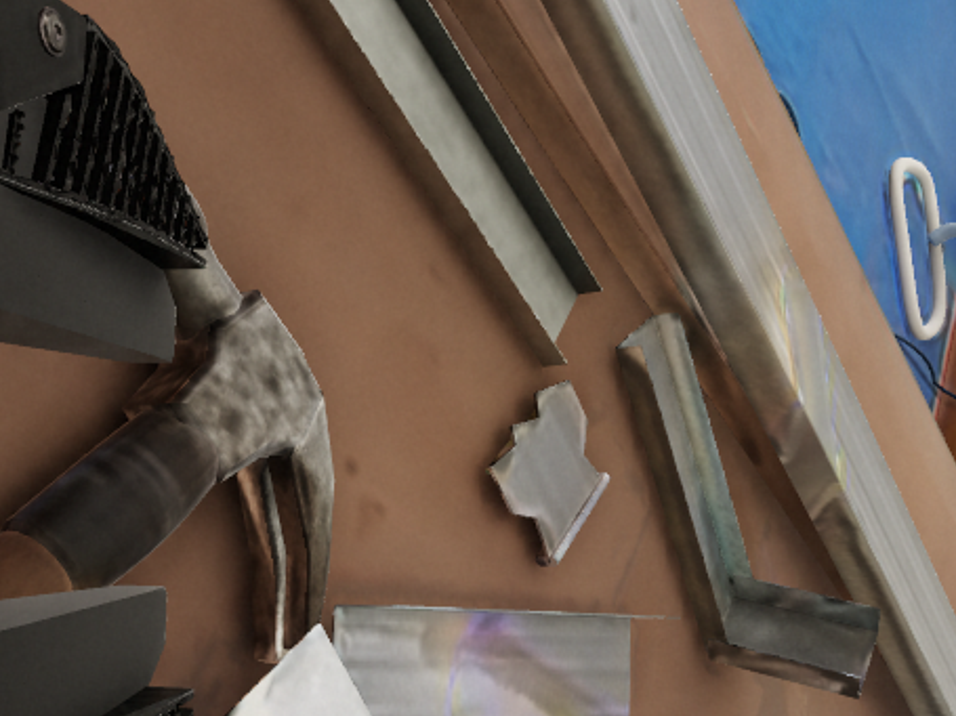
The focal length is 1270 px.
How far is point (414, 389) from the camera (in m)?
0.370
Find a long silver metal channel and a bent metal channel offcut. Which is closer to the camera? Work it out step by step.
Long silver metal channel: pixel (711, 202), depth: about 44.7 cm
Bent metal channel offcut: pixel (826, 647), depth: about 49.5 cm
Depths: 44.7 < 49.5
Closer to the camera: long silver metal channel
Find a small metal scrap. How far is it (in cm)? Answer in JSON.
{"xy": [553, 473], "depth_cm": 41.2}
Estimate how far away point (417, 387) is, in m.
0.371
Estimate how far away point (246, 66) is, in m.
0.326
